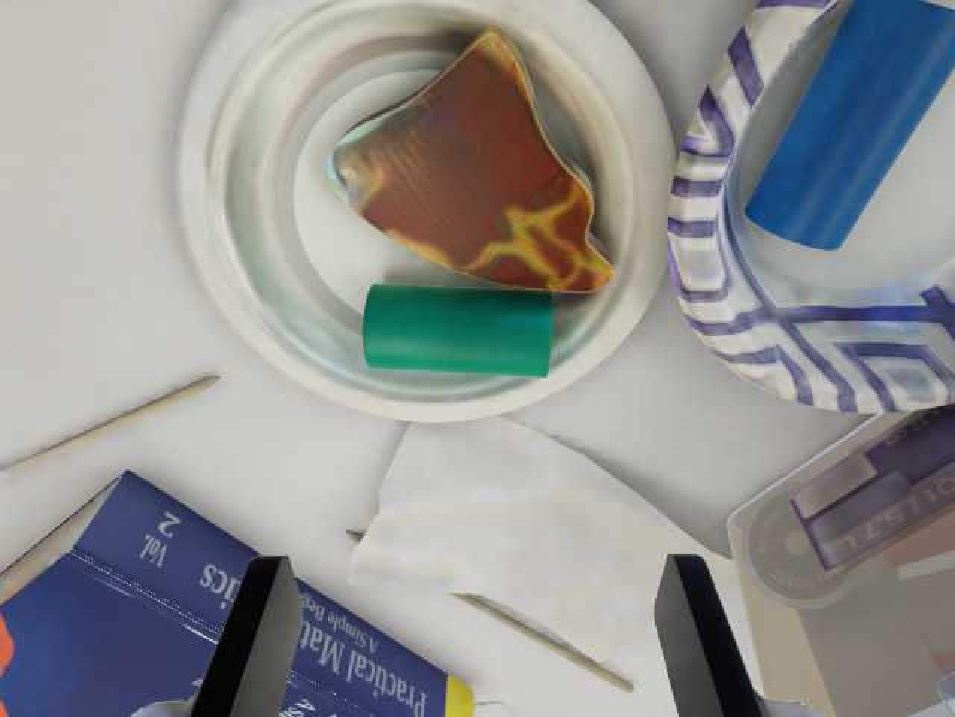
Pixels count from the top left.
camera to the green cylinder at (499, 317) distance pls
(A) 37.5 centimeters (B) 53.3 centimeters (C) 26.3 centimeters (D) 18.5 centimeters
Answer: D
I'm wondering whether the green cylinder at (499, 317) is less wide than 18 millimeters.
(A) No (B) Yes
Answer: A
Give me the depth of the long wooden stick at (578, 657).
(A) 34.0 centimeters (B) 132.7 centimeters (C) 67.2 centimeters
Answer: A
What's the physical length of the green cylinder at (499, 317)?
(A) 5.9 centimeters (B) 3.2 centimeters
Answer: A
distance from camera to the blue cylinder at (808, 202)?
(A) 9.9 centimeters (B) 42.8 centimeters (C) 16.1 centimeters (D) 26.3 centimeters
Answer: C
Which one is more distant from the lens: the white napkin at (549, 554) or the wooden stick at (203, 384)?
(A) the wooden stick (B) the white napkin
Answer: B
